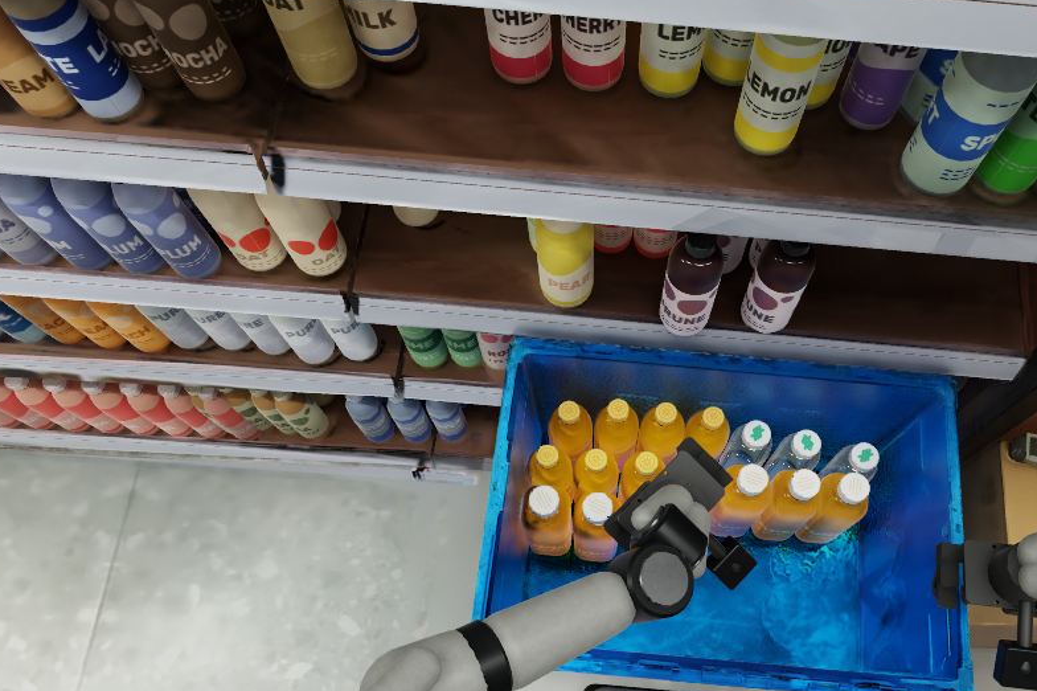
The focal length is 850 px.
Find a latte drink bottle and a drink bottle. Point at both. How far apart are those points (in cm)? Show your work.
Latte drink bottle: at (77, 46), depth ≈ 73.9 cm
Drink bottle: at (939, 172), depth ≈ 78.7 cm
Gap in the image plane ≈ 77.8 cm
Depth gap = 78.7 − 73.9 = 4.8 cm
Distance = √(gap in the image plane² + depth gap²) = √(77.8² + 4.8²) = 77.9 cm
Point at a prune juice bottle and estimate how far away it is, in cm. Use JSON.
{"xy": [688, 266], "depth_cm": 95.2}
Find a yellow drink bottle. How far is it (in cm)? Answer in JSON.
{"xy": [566, 273], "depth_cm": 102.2}
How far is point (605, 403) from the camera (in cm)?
125.6
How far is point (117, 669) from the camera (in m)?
1.671
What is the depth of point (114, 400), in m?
1.554
